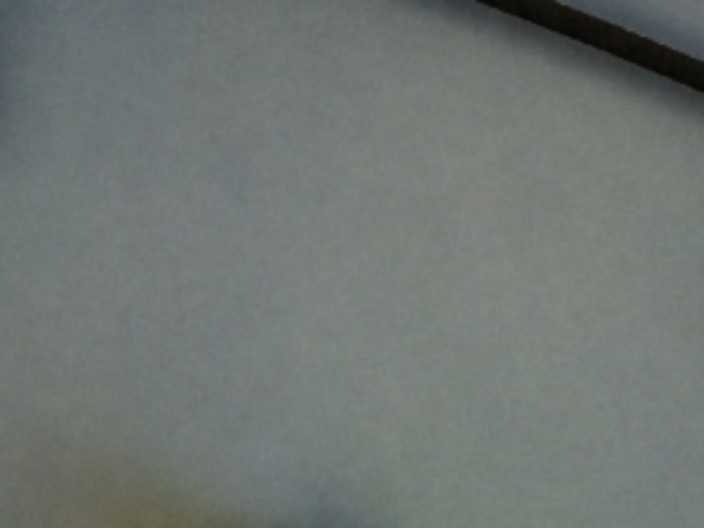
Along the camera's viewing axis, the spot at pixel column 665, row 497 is 11.4 in out.
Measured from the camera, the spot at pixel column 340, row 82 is 11.1 in away.
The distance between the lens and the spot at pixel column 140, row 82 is 10.8 in.
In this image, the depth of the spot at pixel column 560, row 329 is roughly 11.3 in.
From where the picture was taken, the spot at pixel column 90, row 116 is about 10.8 in away.
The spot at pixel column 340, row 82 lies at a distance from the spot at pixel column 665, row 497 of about 4.6 in.
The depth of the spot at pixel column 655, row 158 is 11.4 in.
